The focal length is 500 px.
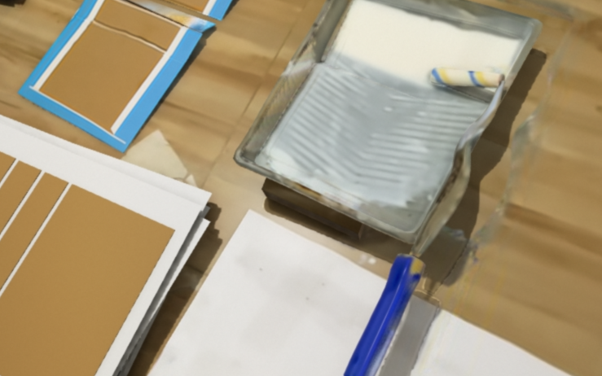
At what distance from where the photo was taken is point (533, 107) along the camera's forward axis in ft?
2.24

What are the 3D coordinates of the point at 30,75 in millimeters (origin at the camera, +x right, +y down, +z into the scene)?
(-450, -188, 837)

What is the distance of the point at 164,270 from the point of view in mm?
622

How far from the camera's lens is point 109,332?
23.71 inches

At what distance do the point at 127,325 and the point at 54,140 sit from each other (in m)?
0.32

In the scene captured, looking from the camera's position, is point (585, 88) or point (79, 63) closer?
point (585, 88)

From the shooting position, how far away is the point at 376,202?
613 mm

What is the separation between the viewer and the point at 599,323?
0.57 m

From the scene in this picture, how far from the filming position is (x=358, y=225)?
631 millimetres

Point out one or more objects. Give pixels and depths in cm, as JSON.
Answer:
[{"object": "blue edged brown cover", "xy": [105, 61], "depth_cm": 81.7}]

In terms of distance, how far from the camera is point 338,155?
0.64 m

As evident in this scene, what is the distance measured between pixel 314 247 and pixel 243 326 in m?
0.14

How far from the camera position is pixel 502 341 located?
580mm

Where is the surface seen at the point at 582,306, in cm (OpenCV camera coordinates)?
(32.8, 13.8, 58.3)

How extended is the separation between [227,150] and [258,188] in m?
0.08

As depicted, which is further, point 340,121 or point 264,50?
point 264,50

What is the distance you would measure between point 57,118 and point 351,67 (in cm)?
47.5

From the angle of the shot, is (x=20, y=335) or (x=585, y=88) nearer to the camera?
(x=20, y=335)
